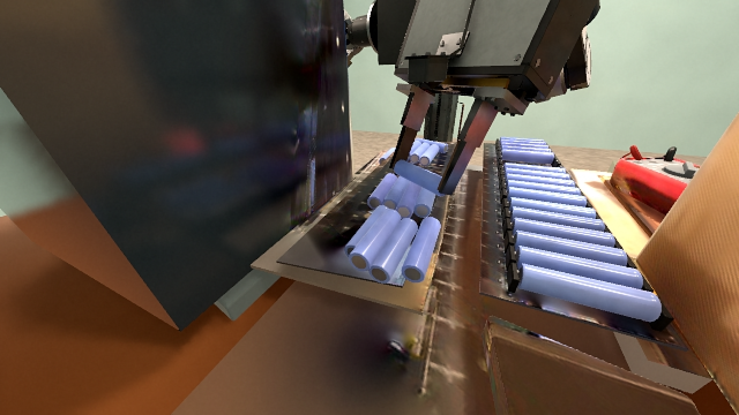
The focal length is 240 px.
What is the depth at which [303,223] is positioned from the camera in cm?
29.5

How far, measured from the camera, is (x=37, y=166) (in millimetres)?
130

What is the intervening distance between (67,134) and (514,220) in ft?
0.968

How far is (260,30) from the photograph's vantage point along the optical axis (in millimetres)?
199

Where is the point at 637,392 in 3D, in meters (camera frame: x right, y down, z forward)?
(0.143, 0.099, 0.126)

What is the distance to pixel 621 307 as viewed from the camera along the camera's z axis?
0.454ft

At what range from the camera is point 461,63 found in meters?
0.190

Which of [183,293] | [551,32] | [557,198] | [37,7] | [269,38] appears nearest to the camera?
[37,7]

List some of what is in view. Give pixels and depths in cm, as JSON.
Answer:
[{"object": "blue cells", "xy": [393, 246], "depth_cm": 19.3}]

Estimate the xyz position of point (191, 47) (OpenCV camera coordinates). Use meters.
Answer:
(-0.117, -0.105, 0.156)

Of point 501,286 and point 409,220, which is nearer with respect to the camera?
point 501,286

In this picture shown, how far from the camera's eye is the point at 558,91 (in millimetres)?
421

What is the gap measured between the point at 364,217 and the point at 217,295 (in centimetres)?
15.5

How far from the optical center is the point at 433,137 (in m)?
1.283

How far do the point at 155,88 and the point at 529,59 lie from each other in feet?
0.761

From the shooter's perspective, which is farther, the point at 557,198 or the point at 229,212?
the point at 557,198

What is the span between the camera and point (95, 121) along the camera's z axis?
123 mm

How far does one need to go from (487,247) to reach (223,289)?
0.775ft
